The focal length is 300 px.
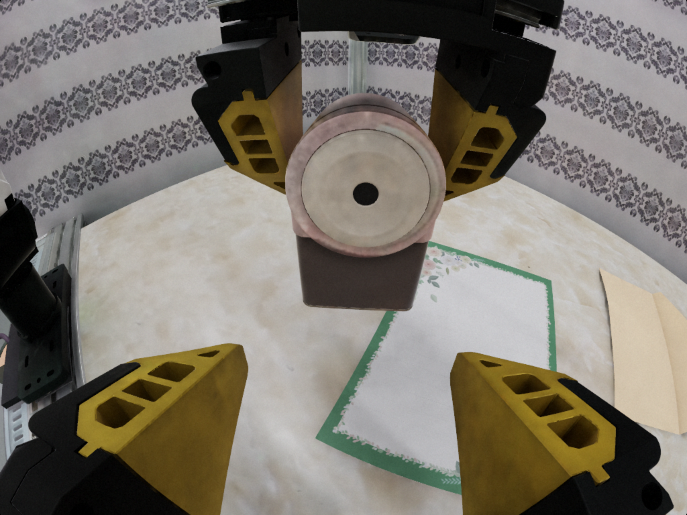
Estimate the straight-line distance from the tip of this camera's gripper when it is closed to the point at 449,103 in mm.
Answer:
100

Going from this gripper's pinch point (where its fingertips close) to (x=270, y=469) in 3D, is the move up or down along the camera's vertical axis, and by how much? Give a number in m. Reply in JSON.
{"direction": "down", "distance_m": 0.101}

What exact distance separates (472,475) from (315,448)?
133 millimetres

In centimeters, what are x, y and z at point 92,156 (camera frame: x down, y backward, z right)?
(-18.9, -38.9, -46.8)

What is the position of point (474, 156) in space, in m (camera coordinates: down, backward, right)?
(-0.040, -0.104, 0.051)

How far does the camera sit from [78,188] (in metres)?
0.392

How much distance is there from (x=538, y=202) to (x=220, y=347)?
527 mm

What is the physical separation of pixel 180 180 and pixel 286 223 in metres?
0.354

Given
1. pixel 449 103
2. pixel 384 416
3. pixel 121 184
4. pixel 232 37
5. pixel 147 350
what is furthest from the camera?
pixel 121 184

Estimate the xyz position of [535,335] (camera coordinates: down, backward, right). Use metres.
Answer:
(0.072, -0.227, 0.178)

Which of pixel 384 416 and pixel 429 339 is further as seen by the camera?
pixel 429 339

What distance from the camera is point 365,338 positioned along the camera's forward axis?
23.5cm

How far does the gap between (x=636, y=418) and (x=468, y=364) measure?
260 mm

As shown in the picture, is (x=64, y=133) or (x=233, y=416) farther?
(x=64, y=133)

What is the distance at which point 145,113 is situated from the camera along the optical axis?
0.426 meters

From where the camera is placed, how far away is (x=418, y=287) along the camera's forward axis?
279 mm

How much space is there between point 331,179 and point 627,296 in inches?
16.00

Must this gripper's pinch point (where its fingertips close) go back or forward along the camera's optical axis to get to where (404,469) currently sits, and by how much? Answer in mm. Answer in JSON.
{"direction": "forward", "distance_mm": 58}

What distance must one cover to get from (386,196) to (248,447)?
179mm

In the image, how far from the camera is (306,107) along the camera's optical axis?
2.200 ft

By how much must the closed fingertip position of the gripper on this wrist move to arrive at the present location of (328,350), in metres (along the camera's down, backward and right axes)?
(0.039, -0.133, -0.015)

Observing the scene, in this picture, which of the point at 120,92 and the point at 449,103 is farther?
the point at 120,92

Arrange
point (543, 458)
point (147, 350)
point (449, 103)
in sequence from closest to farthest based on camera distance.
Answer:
point (543, 458) < point (449, 103) < point (147, 350)

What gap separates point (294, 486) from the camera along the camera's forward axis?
14.4 centimetres

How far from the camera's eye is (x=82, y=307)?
0.798 ft

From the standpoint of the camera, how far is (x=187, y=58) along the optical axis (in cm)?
42.2

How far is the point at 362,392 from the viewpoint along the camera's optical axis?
0.197 m
